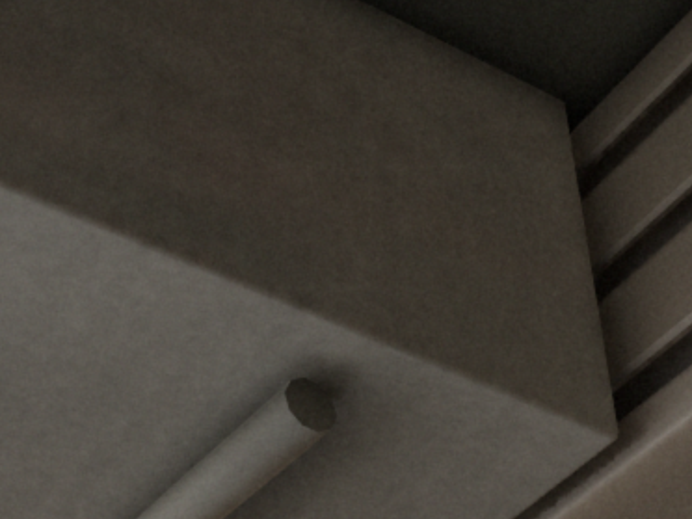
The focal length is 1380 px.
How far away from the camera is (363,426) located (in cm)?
18.5

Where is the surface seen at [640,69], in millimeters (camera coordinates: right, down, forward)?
(47, -31, 226)

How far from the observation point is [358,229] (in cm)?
18.3

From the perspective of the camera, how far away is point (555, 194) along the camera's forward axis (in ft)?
0.706

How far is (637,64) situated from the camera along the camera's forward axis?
0.754 ft

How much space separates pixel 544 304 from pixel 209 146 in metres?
0.053

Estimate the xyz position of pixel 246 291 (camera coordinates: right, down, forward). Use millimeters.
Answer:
(-12, 4, 166)

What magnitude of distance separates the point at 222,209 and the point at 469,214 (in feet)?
0.142

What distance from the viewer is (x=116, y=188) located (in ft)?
0.535

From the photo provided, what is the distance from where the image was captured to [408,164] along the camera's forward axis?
199 mm

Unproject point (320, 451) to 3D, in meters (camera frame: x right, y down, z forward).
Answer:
(-0.003, 0.026, 0.189)

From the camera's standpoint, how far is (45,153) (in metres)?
0.160

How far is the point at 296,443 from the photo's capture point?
175 millimetres

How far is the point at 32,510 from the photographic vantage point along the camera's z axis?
20.1cm
